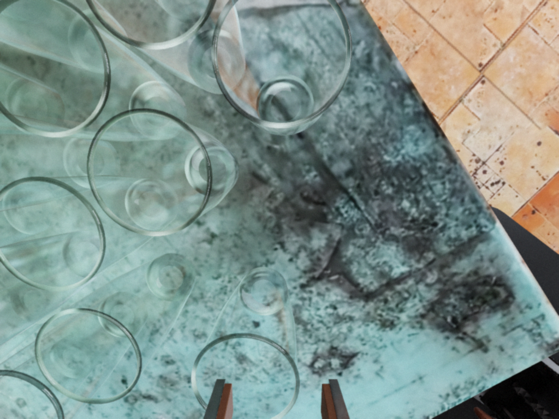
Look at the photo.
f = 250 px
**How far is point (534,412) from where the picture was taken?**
47.5 centimetres.

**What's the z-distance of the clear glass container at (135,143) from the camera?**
Somewhere near 14.8 centimetres.

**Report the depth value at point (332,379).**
Point (332,379) sits about 10.7 centimetres away.

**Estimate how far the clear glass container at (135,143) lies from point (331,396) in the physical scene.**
About 16.2 centimetres, straight-line.

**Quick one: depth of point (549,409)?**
46.0 centimetres from the camera.

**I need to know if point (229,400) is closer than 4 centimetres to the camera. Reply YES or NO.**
NO

